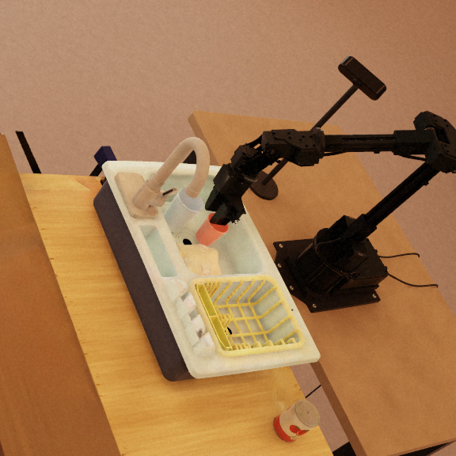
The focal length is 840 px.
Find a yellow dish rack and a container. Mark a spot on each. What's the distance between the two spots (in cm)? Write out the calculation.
Yellow dish rack: pixel (212, 328), depth ≈ 124.0 cm
Container: pixel (291, 423), depth ≈ 127.7 cm
Difference in the image plane ≈ 19.3 cm
Depth difference = 127.7 - 124.0 = 3.7 cm
Total distance = sqrt(difference in the image plane^2 + depth difference^2) = sqrt(19.3^2 + 3.7^2) = 19.7 cm
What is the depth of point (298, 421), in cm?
126.7
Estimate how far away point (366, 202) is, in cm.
189.8
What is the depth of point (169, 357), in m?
1.232
